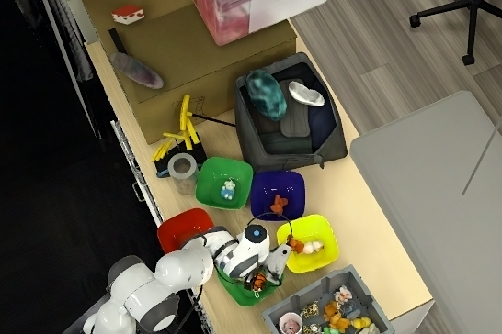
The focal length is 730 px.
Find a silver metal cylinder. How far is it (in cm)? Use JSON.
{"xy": [188, 167], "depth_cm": 270.3}
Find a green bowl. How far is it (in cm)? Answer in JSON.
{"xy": [209, 183], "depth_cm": 273.7}
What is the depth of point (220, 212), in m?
2.71
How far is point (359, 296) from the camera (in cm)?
254.0
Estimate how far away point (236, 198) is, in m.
2.73
